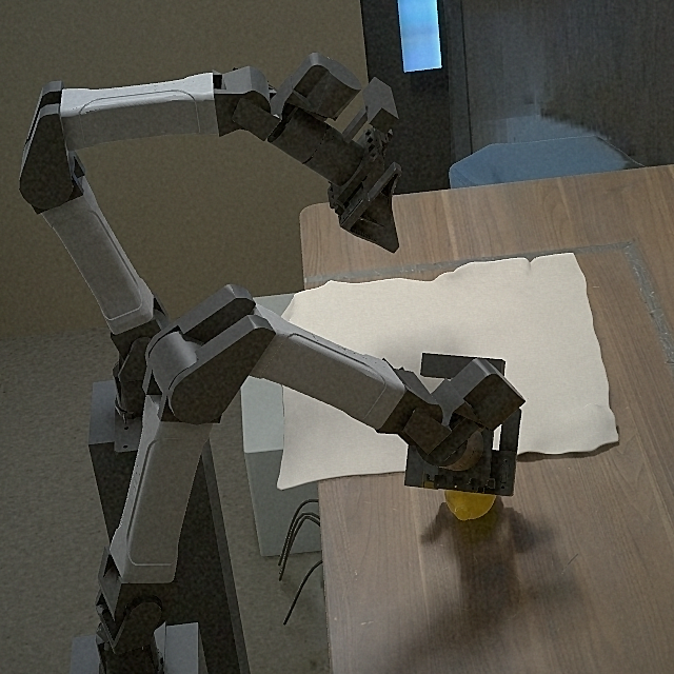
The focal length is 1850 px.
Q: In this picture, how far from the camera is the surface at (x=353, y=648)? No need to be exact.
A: Maybe 2.0 metres.
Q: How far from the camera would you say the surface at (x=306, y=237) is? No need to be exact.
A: The depth is 2.7 metres.
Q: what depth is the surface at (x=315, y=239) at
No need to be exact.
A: 2.7 metres or so.
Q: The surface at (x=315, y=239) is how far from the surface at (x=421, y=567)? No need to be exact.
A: ~0.8 metres
